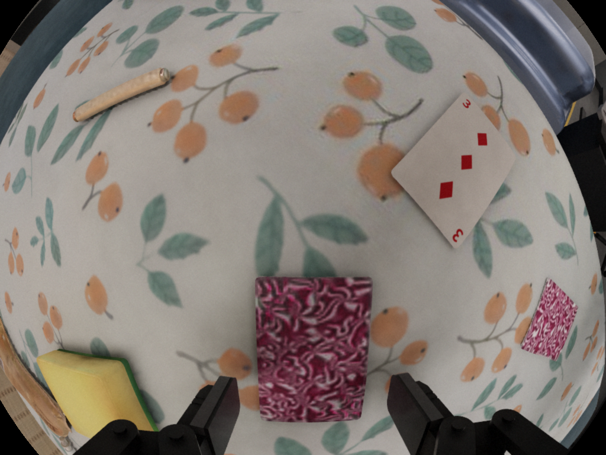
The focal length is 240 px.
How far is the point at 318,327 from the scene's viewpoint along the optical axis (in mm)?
108

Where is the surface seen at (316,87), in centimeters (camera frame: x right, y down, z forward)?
(0.7, -7.6, 11.5)

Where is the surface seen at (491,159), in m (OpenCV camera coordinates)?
(0.116, -0.042, 0.112)

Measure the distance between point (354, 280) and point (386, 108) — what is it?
0.093 metres

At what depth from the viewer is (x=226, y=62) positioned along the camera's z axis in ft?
0.380

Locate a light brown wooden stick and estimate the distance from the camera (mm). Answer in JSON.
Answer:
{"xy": [78, 115], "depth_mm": 104}

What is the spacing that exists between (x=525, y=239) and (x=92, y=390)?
0.289 m

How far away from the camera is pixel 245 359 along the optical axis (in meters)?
0.110

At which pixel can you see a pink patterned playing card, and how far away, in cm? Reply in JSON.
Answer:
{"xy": [552, 324], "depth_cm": 10.8}

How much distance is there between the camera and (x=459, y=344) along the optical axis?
11.0 centimetres

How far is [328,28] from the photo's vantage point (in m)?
0.117

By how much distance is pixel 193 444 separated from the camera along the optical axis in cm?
4.3

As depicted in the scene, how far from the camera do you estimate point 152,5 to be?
4.69 inches

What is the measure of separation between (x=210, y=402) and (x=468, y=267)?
141 millimetres

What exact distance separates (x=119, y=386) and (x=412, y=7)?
335 mm

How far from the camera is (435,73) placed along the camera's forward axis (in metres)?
0.116
